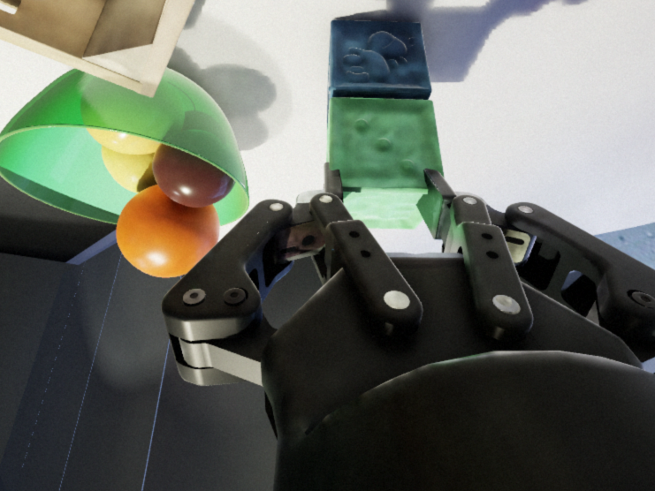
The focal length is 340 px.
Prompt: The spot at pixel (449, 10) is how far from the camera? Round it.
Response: Approximately 18 cm.

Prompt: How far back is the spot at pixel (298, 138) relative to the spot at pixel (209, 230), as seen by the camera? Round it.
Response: 5 cm, approximately.

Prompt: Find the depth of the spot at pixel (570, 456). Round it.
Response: Roughly 4 cm from the viewpoint.

